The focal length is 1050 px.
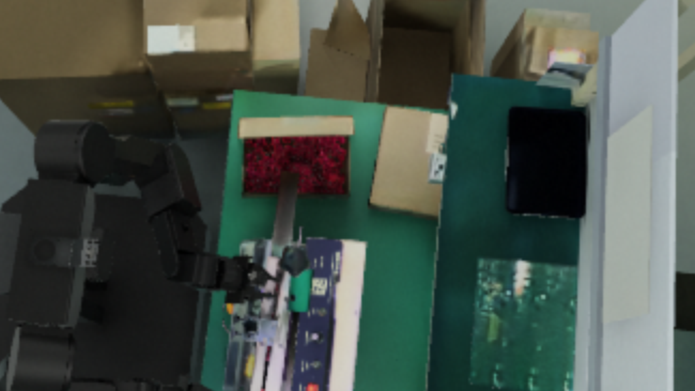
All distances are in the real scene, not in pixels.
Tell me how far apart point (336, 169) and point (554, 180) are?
0.562 meters

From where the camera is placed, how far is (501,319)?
7.415 ft

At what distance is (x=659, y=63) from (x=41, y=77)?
1562mm

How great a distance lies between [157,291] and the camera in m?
2.992

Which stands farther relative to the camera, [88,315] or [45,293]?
[88,315]

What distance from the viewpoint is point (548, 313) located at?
2.269m

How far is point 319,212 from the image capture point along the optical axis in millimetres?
2588

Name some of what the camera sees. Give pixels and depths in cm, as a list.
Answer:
- carton [189, 50]: 253.9 cm
- black tray [550, 146]: 229.5 cm

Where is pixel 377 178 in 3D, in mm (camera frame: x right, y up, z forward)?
(70, 41, 2533)

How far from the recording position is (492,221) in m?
2.298

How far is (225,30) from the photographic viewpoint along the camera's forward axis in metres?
2.553

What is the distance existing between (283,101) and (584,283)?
2.837 feet

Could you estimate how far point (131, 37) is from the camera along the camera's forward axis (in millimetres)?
2668

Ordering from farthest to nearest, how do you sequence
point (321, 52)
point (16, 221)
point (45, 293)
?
1. point (321, 52)
2. point (16, 221)
3. point (45, 293)

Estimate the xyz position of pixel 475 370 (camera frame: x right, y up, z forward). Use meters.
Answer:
(0.262, -0.360, 2.237)

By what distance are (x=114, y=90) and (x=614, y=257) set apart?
4.769ft

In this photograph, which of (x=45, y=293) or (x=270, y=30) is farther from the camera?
(x=270, y=30)

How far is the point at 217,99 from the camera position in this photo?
9.532 feet
